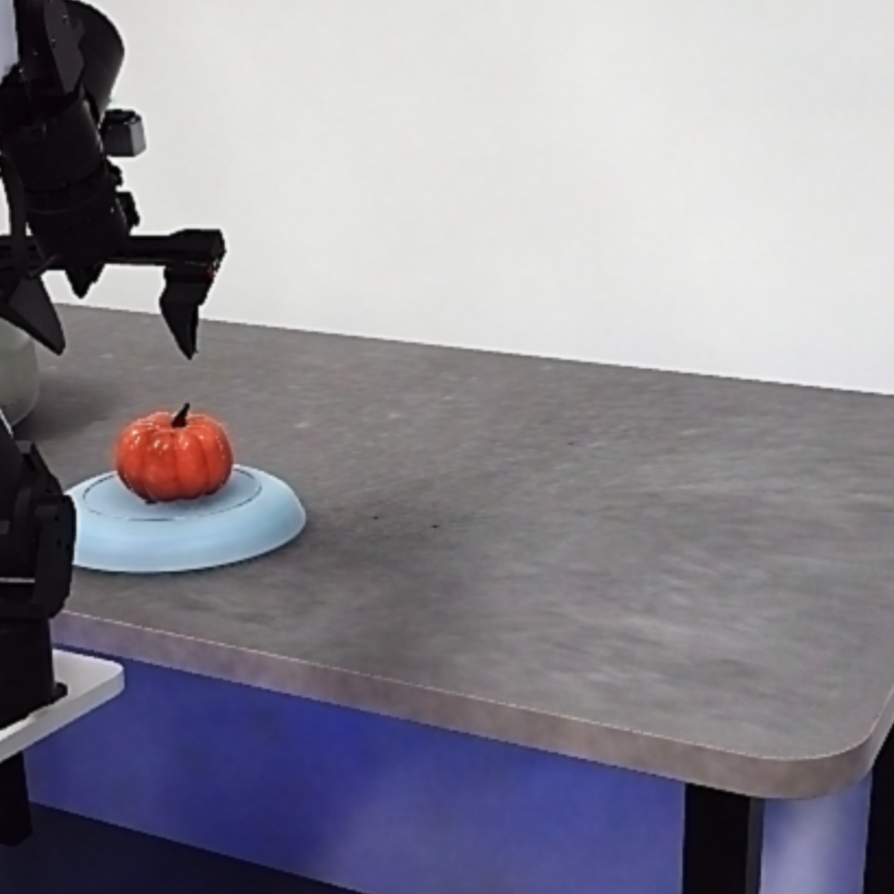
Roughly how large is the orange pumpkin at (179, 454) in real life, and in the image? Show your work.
Real size ≈ 8.4 cm
Endpoints: (118, 475), (228, 439)
Apparent size = √((228 - 118)² + (475 - 439)²) = 116 px
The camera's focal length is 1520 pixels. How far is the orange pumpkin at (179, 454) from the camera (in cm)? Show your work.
Depth = focal length × real size / apparent size = 1520 × 8.4 / 116 = 110.1 cm
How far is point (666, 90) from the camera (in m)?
1.511
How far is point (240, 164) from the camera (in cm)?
174.5
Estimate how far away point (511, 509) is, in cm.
118.1
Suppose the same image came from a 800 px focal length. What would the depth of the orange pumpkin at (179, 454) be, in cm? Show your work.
Depth = focal length × real size / apparent size = 800 × 8.4 / 116 = 57.9 cm
